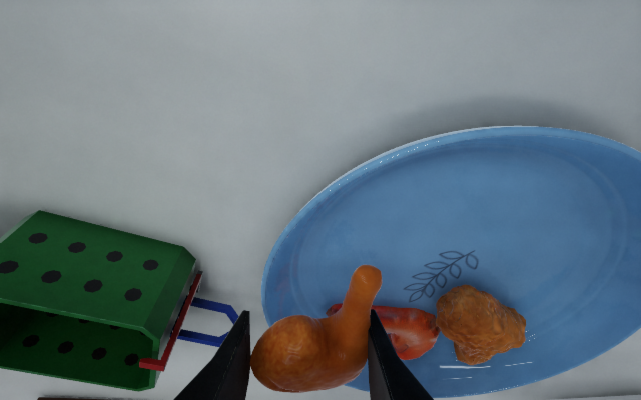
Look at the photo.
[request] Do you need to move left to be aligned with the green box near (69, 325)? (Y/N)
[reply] Y
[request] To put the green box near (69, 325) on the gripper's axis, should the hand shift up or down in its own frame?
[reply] down
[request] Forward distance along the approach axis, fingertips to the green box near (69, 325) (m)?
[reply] 0.047 metres
